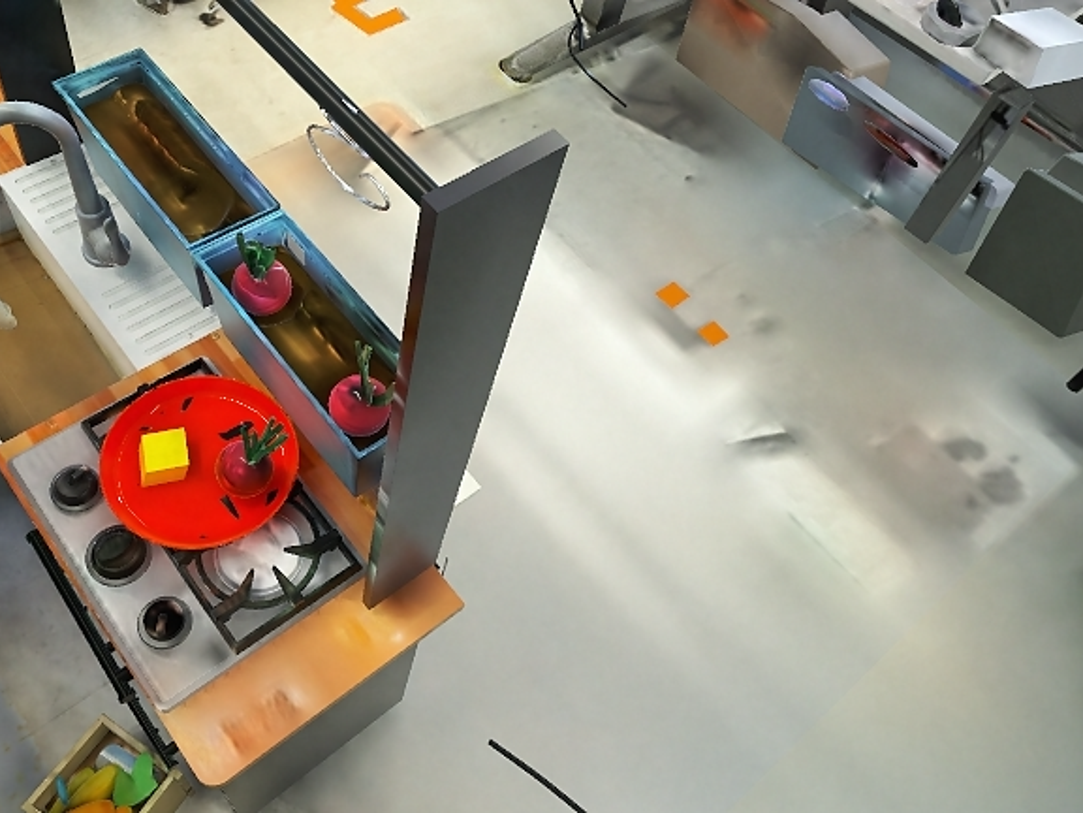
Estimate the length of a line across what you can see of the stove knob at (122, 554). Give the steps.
Actual size: about 4.9 cm
Endpoints: (90, 554), (146, 554)
Size in pixels = 146 - 90 = 56 px
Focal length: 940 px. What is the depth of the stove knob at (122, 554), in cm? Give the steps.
Depth = focal length * actual size / size in pixels = 940 * 4.9 / 56 = 82.2 cm
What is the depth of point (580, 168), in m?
2.03
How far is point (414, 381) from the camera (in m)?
0.54
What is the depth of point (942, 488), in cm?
170.5
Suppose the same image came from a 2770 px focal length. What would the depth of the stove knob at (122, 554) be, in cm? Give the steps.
Depth = focal length * actual size / size in pixels = 2770 * 4.9 / 56 = 242.4 cm
